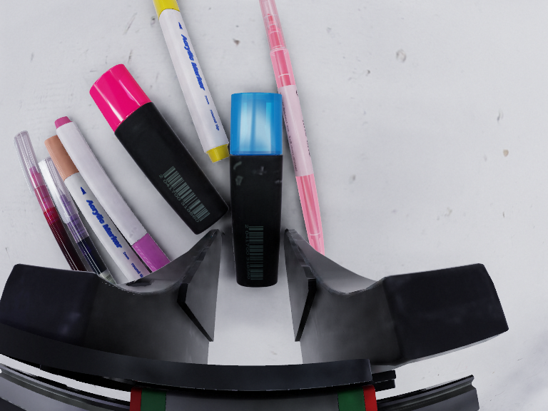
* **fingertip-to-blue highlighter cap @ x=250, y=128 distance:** 50 millimeters
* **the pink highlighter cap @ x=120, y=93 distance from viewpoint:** 127 millimeters
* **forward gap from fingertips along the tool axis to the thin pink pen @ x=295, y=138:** 33 millimeters
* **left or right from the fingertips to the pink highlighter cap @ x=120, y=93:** Left
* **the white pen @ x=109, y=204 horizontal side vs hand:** Left
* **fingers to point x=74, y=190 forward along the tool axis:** 18 millimeters
